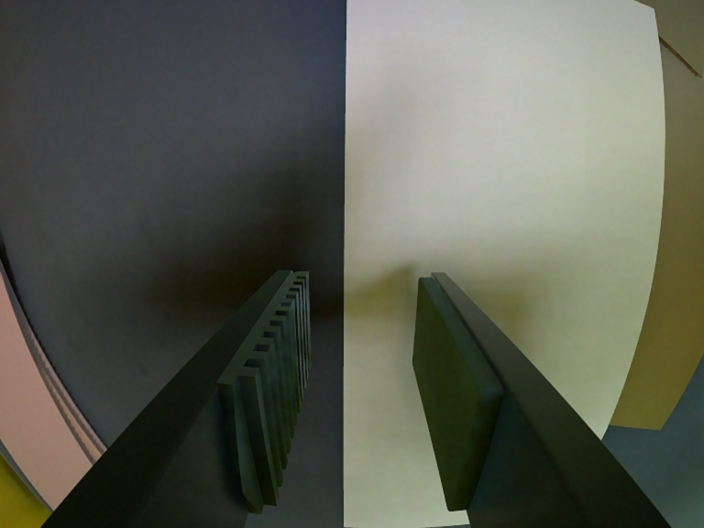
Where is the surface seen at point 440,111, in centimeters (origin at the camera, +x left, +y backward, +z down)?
(-2.4, -8.9, -4.2)

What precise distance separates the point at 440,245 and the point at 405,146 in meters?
0.029

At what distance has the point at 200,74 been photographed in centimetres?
9.0

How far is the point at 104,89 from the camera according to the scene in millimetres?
91

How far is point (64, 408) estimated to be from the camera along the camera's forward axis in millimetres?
120

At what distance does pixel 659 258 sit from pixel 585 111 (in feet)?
0.202

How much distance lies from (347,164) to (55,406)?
0.552 feet

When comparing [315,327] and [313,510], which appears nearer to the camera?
[315,327]

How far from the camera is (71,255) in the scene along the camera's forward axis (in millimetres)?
106

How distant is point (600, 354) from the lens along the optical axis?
4.02 inches

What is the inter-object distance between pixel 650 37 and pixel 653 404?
0.490 ft

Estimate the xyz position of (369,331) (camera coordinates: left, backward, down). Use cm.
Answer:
(-0.5, -10.5, 2.0)

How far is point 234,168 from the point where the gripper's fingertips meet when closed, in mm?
57

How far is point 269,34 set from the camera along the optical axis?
87mm

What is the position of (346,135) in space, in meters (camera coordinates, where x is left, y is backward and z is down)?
(0.001, -0.093, -0.035)

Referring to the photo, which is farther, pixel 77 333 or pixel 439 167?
pixel 77 333

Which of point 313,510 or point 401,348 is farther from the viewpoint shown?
point 313,510

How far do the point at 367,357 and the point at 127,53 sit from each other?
0.423 feet

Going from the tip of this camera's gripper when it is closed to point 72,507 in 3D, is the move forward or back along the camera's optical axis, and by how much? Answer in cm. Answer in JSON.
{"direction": "back", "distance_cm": 6.7}

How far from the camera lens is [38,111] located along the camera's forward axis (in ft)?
0.303

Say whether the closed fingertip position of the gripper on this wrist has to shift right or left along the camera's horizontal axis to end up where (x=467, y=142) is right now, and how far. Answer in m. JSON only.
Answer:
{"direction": "right", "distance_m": 0.030}

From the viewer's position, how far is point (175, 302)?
0.108 meters

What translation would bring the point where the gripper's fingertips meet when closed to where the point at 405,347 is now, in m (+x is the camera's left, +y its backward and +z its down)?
(-0.014, -0.023, 0.012)

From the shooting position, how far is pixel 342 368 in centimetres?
11.1

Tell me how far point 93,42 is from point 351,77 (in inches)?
3.82
